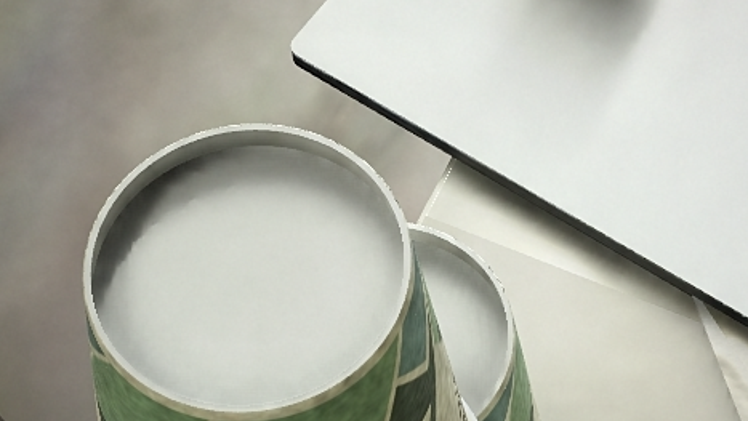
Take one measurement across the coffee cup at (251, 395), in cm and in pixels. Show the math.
True span ≈ 7.2 cm
Opposite edges: (96, 404), (456, 384)
Span in the image = sqrt((456 - 96)^2 + (404 - 384)^2) = 361 px
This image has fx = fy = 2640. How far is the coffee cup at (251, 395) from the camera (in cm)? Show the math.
Distance = focal length * true span / span in the image = 2640 * 7.2 / 361 = 52.7 cm
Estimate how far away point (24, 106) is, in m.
1.796
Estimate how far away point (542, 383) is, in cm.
72.7
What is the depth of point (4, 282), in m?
1.734
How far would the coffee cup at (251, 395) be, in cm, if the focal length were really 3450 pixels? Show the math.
Distance = focal length * true span / span in the image = 3450 * 7.2 / 361 = 68.8 cm
